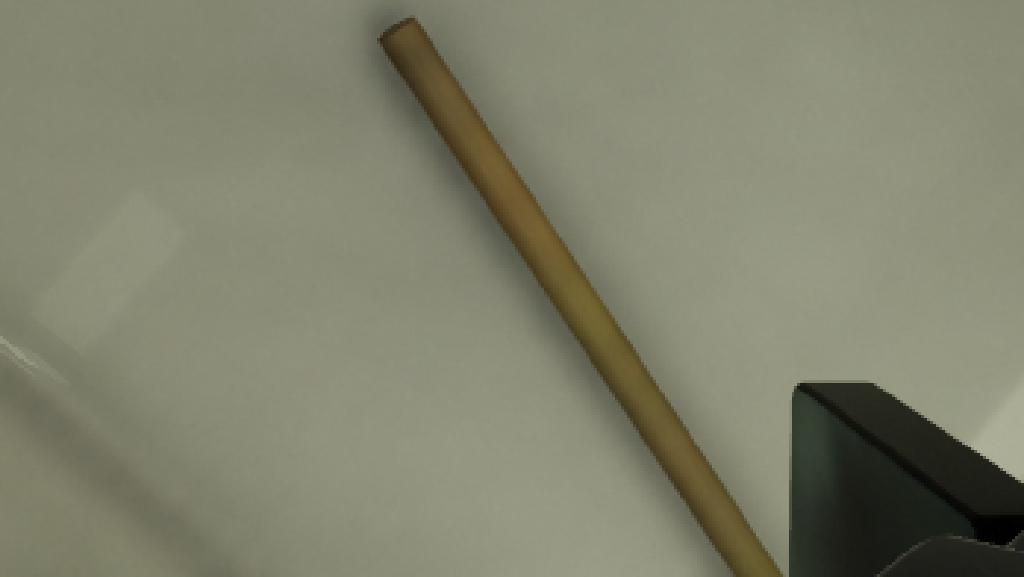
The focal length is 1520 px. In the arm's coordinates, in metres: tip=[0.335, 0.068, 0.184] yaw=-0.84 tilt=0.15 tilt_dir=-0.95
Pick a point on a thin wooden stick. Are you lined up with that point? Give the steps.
Thin wooden stick: at (719, 504)
Spot straight below the gripper: (196, 234)
Offset right in the image ≈ 0.096 m
Offset up in the image ≈ -0.051 m
Image right, in the arm's axes = (cos(yaw), sin(yaw)) = (cos(-0.84), sin(-0.84)) = (0.667, -0.745)
Image up, in the arm's axes = (-sin(yaw), cos(yaw)) = (0.745, 0.667)
Move = offset right × image right + offset up × image up = 0.096 × (0.667, -0.745) + (-0.051) × (0.745, 0.667) = (0.026, -0.106) m
Target = tip + move = (0.335, 0.068) + (0.026, -0.106) = (0.361, -0.038) m
Distance to move = √(0.026² + (-0.106)²) = 0.109 m
Lined up (within 0.02 m)? 0.109 ≥ 0.02, so no
